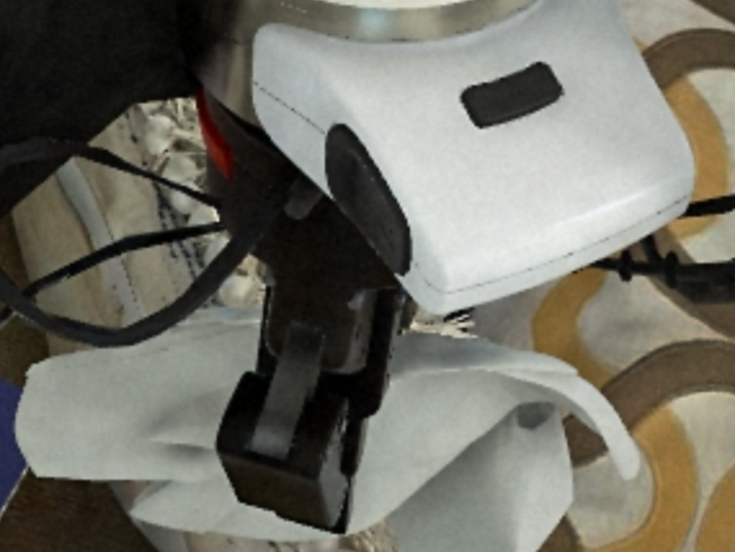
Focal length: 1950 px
Operator: camera to the surface at <321, 385> distance pls
A: 104.0 centimetres
B: 73.3 centimetres
C: 36.4 centimetres
D: 51.6 centimetres
Robot: D
Operator: camera to the white cloth at pixel <468, 450> distance pls
A: 36.8 centimetres
B: 98.2 centimetres
C: 22.5 centimetres
D: 60.1 centimetres
Robot: D
Operator: camera to the surface at <413, 150> distance pls
A: 21.0 centimetres
B: 38.4 centimetres
Robot: B
Operator: camera to the surface at <390, 297> distance pls
A: 200.6 centimetres
B: 404.1 centimetres
C: 49.4 centimetres
D: 99.5 centimetres
Robot: C
Operator: camera to the surface at <470, 179> distance pls
A: 38.3 centimetres
B: 17.6 centimetres
C: 11.9 centimetres
D: 25.9 centimetres
Robot: A
Operator: camera to the surface at <202, 499> distance pls
A: 215.5 centimetres
B: 90.8 centimetres
C: 59.0 centimetres
D: 139.9 centimetres
Robot: C
Operator: How much more distant from the viewpoint is the surface at <643, 323> than the surface at <163, 437>?
A: 24.2 centimetres
B: 40.8 centimetres
Robot: A
Operator: need distance the surface at <163, 437> to the white cloth at pixel <468, 450>
A: 6.6 centimetres
B: 9.8 centimetres
Robot: B
